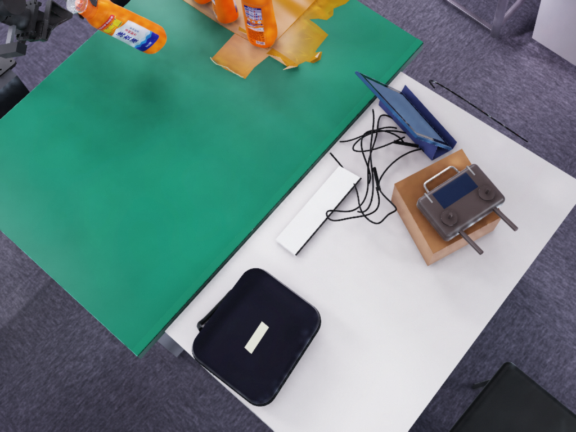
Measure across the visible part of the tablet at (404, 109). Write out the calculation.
Actual span ~ 9.3 cm
Opposite edges: (393, 120), (417, 97)
Apparent span = sqrt((417 - 393)**2 + (120 - 97)**2) = 33 px
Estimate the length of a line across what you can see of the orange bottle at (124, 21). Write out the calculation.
Actual span ~ 8.5 cm
Opposite edges: (116, 38), (130, 11)
Apparent span = sqrt((130 - 116)**2 + (38 - 11)**2) = 30 px
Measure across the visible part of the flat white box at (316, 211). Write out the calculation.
Actual span ~ 28.0 cm
Opposite edges: (285, 248), (350, 172)
Apparent span = sqrt((350 - 285)**2 + (248 - 172)**2) = 100 px
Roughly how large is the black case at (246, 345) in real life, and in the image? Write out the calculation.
Actual span ~ 27.4 cm
Opposite edges: (221, 380), (289, 288)
Apparent span = sqrt((289 - 221)**2 + (380 - 288)**2) = 114 px
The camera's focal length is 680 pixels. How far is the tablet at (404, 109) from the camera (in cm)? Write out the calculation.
Distance from the camera = focal length * actual span / apparent span = 680 * 9.3 / 33 = 191.6 cm
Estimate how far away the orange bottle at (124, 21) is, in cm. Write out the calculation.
Distance from the camera = focal length * actual span / apparent span = 680 * 8.5 / 30 = 192.7 cm
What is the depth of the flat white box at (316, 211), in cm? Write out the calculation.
Distance from the camera = focal length * actual span / apparent span = 680 * 28.0 / 100 = 190.4 cm
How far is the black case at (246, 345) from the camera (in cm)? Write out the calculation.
Distance from the camera = focal length * actual span / apparent span = 680 * 27.4 / 114 = 163.4 cm
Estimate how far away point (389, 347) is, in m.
1.707
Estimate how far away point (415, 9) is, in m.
2.950
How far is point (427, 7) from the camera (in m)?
2.951
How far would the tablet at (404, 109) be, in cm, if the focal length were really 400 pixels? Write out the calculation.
Distance from the camera = focal length * actual span / apparent span = 400 * 9.3 / 33 = 112.7 cm
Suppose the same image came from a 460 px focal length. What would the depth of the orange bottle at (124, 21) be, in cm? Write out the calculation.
Distance from the camera = focal length * actual span / apparent span = 460 * 8.5 / 30 = 130.3 cm
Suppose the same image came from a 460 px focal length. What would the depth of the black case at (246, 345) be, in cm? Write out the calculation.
Distance from the camera = focal length * actual span / apparent span = 460 * 27.4 / 114 = 110.6 cm
